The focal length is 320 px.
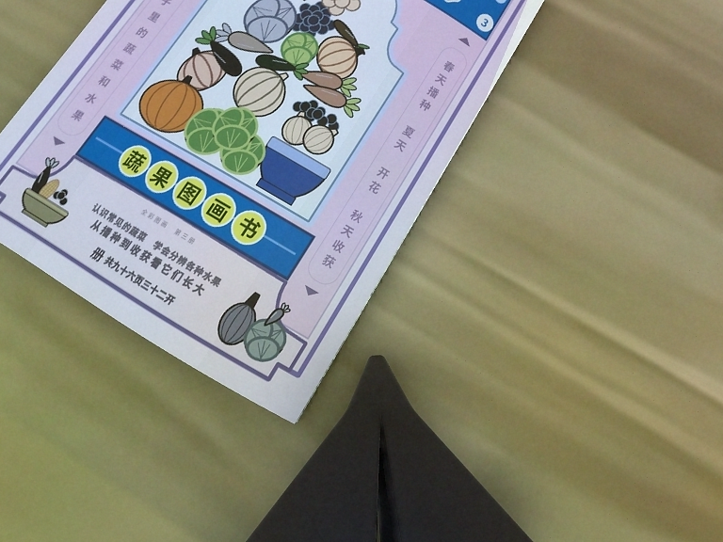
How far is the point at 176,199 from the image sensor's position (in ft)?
0.37

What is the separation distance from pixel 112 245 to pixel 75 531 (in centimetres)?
9.3

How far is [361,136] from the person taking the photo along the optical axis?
0.11 metres

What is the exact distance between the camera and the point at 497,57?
120 millimetres

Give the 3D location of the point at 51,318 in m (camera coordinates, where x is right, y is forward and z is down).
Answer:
(-0.107, 0.118, 0.016)

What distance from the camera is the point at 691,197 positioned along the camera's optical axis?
118 millimetres

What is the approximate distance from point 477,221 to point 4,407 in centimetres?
17.5

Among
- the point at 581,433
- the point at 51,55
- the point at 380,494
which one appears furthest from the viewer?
the point at 51,55

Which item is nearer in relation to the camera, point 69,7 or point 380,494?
point 380,494

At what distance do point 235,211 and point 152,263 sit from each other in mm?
31

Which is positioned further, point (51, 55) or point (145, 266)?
point (51, 55)

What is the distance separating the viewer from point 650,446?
107 mm

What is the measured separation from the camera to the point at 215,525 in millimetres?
109

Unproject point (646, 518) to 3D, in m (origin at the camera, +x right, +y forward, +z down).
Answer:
(0.097, 0.105, 0.084)

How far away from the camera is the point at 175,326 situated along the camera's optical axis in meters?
0.11

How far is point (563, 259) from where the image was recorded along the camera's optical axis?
11.6 cm

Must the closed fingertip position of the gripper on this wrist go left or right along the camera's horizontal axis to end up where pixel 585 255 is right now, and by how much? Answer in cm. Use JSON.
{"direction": "right", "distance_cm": 7.8}

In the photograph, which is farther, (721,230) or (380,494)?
(721,230)

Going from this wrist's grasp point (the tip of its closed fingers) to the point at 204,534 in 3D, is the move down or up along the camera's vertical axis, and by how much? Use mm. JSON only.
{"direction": "down", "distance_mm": 52}

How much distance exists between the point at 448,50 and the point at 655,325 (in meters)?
0.13

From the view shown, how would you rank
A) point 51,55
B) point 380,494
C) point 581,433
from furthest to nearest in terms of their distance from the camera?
point 51,55 → point 581,433 → point 380,494

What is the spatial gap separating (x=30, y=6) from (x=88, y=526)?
0.629ft

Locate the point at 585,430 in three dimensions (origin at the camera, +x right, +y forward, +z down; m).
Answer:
(0.079, 0.109, 0.056)

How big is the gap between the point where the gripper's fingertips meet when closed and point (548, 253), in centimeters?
7.6

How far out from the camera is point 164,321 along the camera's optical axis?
4.19 inches

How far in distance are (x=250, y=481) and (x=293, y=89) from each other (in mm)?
135

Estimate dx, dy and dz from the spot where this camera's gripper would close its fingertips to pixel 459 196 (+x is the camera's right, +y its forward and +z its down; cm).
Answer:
(3.2, 1.0, -6.2)
